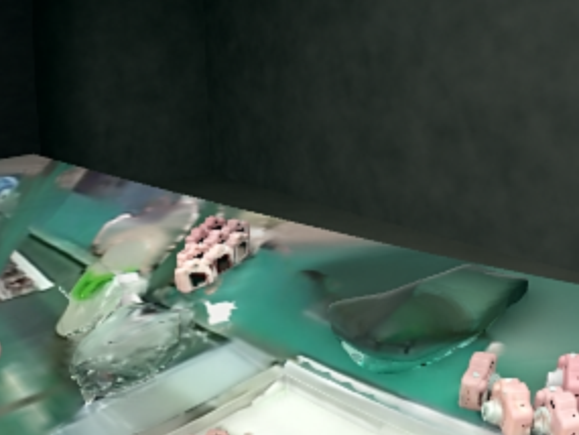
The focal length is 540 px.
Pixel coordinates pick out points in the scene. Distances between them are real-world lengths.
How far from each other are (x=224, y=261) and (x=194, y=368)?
1.285ft

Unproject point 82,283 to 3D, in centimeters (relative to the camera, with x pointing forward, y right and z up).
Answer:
(101.4, -41.1, -13.7)

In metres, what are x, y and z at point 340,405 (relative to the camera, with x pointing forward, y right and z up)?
(0.650, 0.062, -0.238)

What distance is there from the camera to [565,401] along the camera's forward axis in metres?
0.536

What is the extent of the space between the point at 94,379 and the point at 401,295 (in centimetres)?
48.8

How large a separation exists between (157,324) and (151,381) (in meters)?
0.124

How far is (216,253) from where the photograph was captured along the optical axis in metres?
1.112

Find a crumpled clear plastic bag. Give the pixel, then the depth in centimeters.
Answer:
[122,366], 70.6 centimeters

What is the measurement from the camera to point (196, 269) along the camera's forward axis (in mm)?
1046

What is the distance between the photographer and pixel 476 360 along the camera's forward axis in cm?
64.9

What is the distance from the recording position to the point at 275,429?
2.060 feet

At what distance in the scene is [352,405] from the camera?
0.639 m

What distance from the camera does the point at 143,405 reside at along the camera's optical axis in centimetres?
67.1

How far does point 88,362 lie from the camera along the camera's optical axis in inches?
26.91
